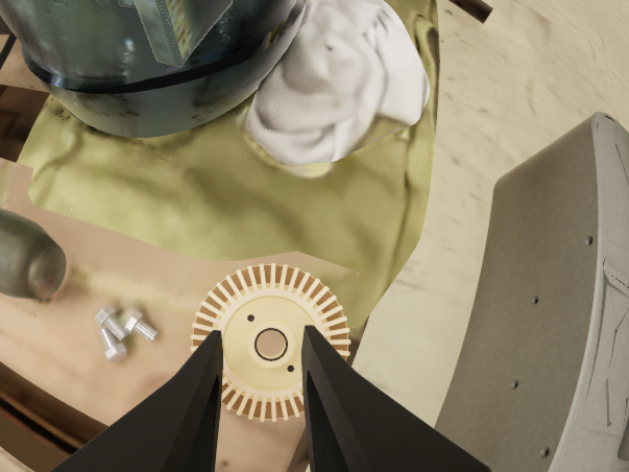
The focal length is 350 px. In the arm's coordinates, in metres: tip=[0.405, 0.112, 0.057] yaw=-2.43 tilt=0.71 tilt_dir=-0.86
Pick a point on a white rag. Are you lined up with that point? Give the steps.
White rag: pixel (335, 112)
Where the gripper would land if lowered straight down: (262, 338)
Gap right in the picture ≈ 0.026 m
Gap up in the picture ≈ 0.083 m
Picture right, in the arm's axes = (cos(yaw), sin(yaw)) = (cos(-2.43), sin(-2.43)) = (-0.757, -0.653)
Picture up, in the arm's axes = (-sin(yaw), cos(yaw)) = (0.653, -0.757)
Move = gap right * picture right + gap up * picture up = 0.026 * (-0.757, -0.653) + 0.083 * (0.653, -0.757) = (0.035, -0.080) m
Goal = tip + move = (0.405, 0.112) + (0.035, -0.080) = (0.440, 0.032) m
Distance to move = sqrt(0.035^2 + (-0.080)^2) = 0.087 m
Lined up (within 0.02 m)? 0.087 >= 0.02, so no
